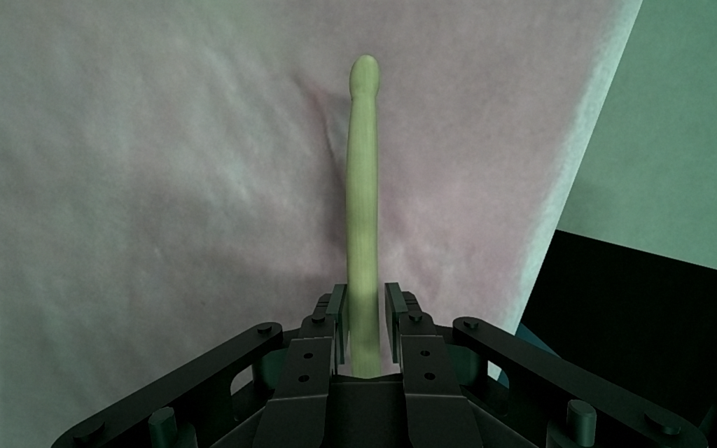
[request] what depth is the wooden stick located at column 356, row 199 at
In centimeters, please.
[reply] About 13.2 centimeters.
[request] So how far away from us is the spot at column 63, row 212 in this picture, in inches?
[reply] About 7.1 inches.
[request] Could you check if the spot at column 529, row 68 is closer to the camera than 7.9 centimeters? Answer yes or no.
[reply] No.
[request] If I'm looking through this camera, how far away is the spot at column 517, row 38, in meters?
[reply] About 0.165 meters.
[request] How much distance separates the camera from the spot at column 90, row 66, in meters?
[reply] About 0.167 meters.
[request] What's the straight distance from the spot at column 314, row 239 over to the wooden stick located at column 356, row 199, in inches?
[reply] About 2.4 inches.
